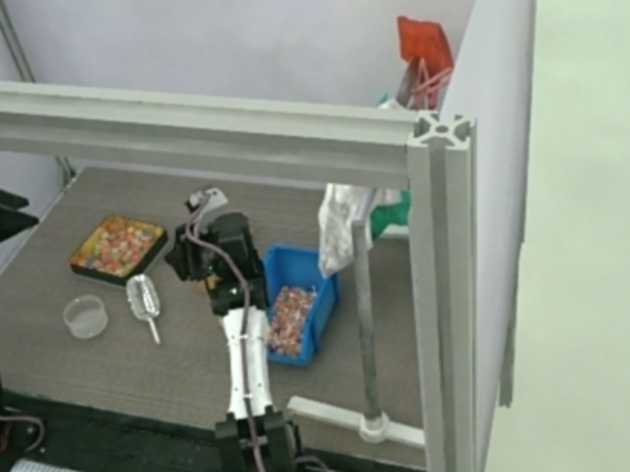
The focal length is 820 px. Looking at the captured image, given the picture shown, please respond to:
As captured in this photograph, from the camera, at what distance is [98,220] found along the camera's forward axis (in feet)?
6.84

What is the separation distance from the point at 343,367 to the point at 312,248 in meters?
0.35

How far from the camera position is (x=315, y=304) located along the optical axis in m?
1.63

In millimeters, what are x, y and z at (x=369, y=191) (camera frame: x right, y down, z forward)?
(84, -68, 1253)

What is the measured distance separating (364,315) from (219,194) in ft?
1.01

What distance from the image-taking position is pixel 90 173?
223.3 centimetres

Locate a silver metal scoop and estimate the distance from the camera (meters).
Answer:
(149, 301), 1.835 meters

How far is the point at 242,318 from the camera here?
121.0cm

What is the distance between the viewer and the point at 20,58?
79.60 inches

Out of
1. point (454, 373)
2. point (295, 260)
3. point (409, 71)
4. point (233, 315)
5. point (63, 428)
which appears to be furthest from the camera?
point (295, 260)

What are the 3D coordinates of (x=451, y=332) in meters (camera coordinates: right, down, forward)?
(0.107, 0.075, 0.640)

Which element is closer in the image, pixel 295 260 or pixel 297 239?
pixel 295 260

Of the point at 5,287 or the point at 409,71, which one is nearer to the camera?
the point at 409,71

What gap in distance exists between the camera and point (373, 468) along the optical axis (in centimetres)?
149.2

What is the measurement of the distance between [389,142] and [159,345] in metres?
1.32

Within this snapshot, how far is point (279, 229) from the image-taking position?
77.60 inches

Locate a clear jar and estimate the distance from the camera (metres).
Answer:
(95, 323), 1.780 metres

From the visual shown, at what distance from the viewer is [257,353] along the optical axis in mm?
1169

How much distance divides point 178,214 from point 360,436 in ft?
2.62
